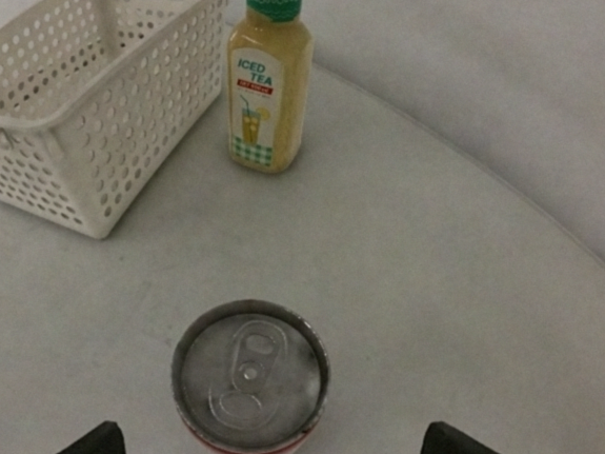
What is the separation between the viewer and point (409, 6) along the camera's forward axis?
1.252ft

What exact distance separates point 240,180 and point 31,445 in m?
0.284

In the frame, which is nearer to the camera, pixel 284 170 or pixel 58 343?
pixel 58 343

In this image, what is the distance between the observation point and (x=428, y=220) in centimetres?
37.9

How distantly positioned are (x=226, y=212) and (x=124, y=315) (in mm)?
124

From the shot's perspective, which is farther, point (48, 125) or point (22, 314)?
point (22, 314)

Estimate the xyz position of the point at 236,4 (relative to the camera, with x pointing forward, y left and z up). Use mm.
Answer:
(535, 89, 319)

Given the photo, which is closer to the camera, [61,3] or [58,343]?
[58,343]

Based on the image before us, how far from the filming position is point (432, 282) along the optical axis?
13.32 inches

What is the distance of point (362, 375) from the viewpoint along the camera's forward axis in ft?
0.930

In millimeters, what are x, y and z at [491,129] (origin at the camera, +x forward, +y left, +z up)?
(403, -198, 107)

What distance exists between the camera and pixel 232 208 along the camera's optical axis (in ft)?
1.185

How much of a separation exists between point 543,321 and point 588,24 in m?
0.264

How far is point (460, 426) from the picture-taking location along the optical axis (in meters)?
0.266

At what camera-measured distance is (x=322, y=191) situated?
38.4cm

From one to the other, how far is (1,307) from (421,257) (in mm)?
361

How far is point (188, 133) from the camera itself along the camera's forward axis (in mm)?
415
